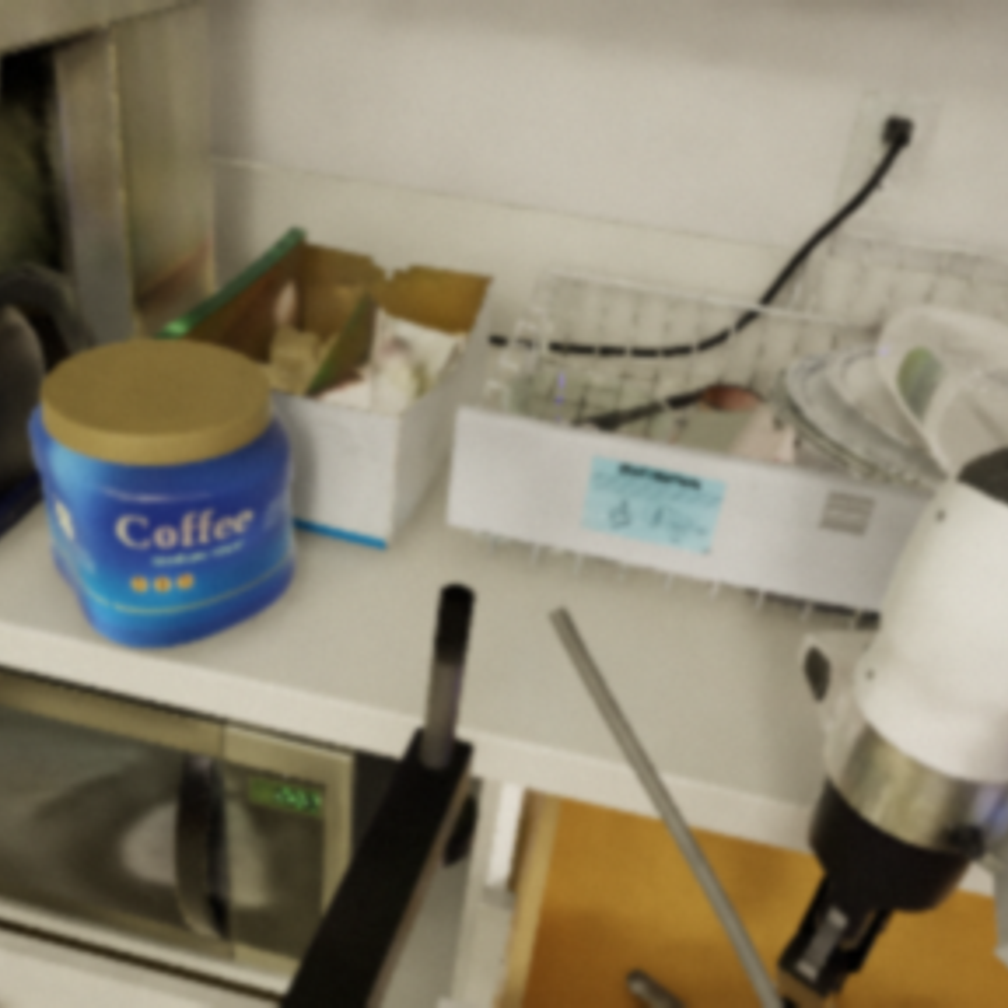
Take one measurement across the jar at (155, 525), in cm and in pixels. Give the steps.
Real size ≈ 16.2 cm
Edge pixels: (49, 525), (289, 525)
Size in the image = 289 − 49 = 240 px
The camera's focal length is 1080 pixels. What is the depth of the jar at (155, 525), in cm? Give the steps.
Distance = focal length × real size ÷ size in the image = 1080 × 16.2 ÷ 240 = 72.9 cm
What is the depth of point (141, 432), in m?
0.661
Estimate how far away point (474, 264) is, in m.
1.187
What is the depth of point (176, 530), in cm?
67.3
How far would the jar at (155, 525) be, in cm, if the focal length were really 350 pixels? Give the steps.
Distance = focal length × real size ÷ size in the image = 350 × 16.2 ÷ 240 = 23.6 cm
